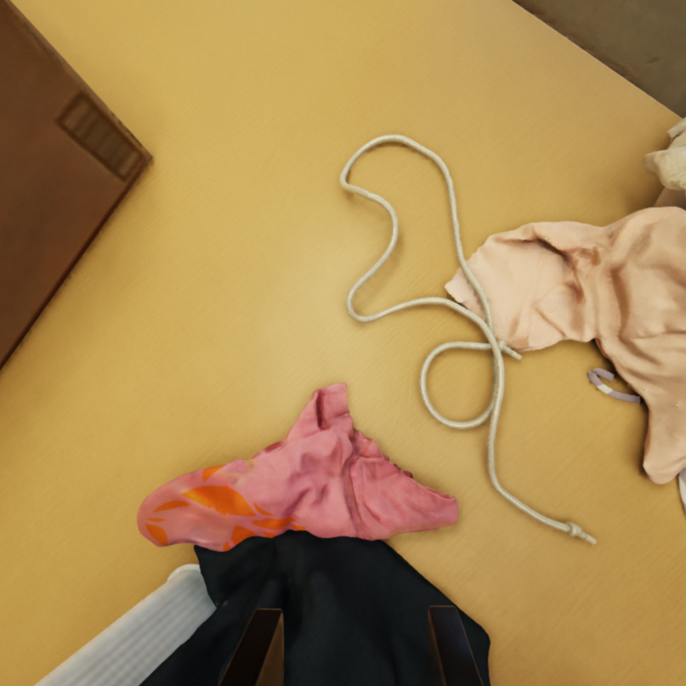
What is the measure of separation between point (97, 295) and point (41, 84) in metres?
0.187

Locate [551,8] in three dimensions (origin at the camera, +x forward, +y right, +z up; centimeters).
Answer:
(37.9, 23.7, 36.5)

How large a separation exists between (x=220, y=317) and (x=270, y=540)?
0.756 feet

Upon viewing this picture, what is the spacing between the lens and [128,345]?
1.244 feet

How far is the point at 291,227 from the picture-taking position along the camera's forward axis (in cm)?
38.0

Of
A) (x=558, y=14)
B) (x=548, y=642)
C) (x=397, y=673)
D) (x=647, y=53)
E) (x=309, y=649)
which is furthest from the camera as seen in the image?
(x=558, y=14)

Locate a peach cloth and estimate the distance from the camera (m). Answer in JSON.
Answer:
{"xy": [677, 342], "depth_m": 0.225}

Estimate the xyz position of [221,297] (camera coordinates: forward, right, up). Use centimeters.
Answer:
(37.4, -12.9, 4.3)

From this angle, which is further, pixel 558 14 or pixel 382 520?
pixel 558 14

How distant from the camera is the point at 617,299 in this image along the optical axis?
0.254 metres

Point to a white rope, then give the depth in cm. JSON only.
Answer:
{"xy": [575, 530], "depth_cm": 24.2}

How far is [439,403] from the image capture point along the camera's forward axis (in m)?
0.303

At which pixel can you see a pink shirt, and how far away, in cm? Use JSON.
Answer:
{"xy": [378, 497], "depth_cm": 26.5}

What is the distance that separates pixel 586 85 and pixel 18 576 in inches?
31.16

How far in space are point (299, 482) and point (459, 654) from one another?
22.2cm

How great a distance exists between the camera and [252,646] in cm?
6.7

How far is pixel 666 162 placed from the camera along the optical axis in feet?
0.810

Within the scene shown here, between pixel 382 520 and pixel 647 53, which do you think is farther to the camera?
pixel 647 53

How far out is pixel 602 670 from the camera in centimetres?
22.3

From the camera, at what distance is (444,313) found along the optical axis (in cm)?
32.5
